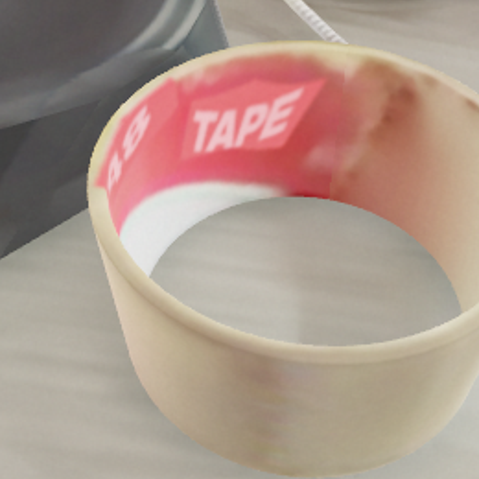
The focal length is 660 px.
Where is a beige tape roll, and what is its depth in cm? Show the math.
Pixel: (395, 124)
Edge pixels: (190, 438), (397, 55)
Size in pixels = √((397 - 190)² + (438 - 55)²) = 435 px
Real size ≈ 9.3 cm
Distance = focal length · real size / size in pixels = 660 · 9.3 / 435 = 14.1 cm
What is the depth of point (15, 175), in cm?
15.8
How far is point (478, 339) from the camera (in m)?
0.11
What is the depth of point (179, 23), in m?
0.17
